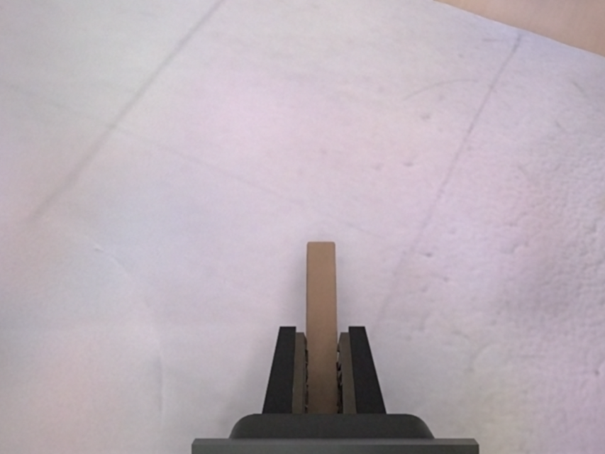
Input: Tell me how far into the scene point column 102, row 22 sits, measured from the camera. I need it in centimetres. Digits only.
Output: 28.7
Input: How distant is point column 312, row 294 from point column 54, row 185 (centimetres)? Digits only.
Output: 11.6
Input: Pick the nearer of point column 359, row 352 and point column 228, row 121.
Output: point column 359, row 352
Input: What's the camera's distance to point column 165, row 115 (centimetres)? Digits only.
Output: 25.9
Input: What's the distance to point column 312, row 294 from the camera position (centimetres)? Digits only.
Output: 18.3
